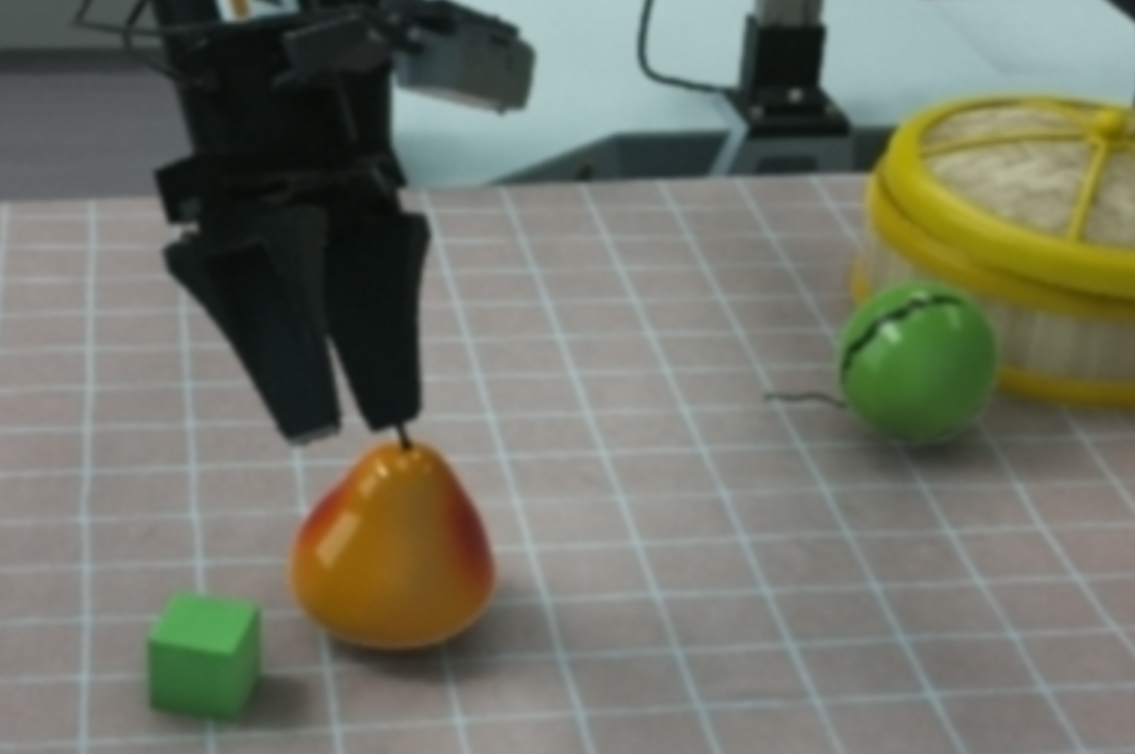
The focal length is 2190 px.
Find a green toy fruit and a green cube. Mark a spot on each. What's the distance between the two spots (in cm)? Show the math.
Green toy fruit: at (887, 354), depth: about 100.4 cm
Green cube: at (208, 641), depth: about 81.6 cm
Difference across the image: about 30.4 cm
Depth difference = 100.4 - 81.6 = 18.8 cm
Straight-line distance = sqrt(difference across the image^2 + depth difference^2) = sqrt(30.4^2 + 18.8^2) = 35.7 cm
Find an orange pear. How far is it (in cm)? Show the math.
Pixel: (420, 572)
Edges: (325, 631), (465, 490)
Apparent span = sqrt((465 - 325)^2 + (631 - 490)^2) = 199 px
Physical span: about 7.7 cm
Distance = focal length * physical span / apparent span = 2190 * 7.7 / 199 = 84.7 cm
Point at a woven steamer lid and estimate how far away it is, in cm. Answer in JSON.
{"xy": [1022, 169], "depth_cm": 110.3}
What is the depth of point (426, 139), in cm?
135.4
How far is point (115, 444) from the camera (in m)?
0.999
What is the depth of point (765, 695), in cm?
86.2
